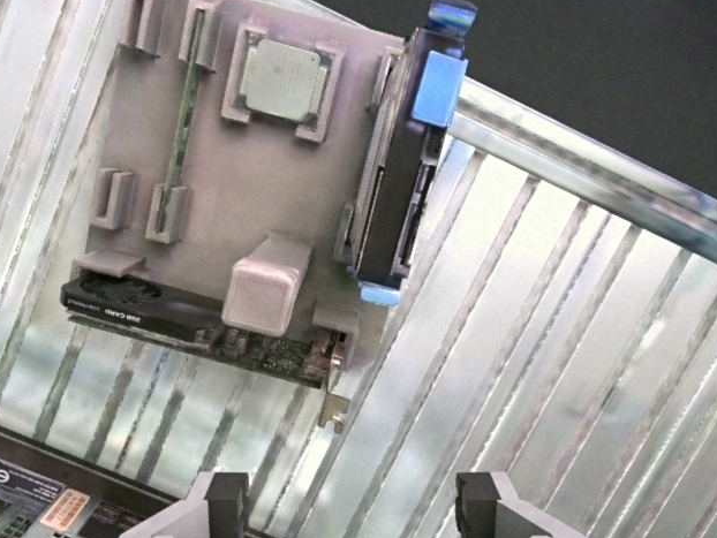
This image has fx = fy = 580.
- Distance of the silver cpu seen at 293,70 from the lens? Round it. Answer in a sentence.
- I'd estimate 35 centimetres.
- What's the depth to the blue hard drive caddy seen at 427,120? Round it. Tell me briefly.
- Estimated at 22 centimetres.
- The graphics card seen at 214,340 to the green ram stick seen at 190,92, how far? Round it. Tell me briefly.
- About 15 centimetres apart.
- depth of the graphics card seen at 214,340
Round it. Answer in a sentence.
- The graphics card seen at 214,340 sits about 33 centimetres away.
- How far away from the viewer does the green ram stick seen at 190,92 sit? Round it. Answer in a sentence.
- The green ram stick seen at 190,92 sits about 35 centimetres away.
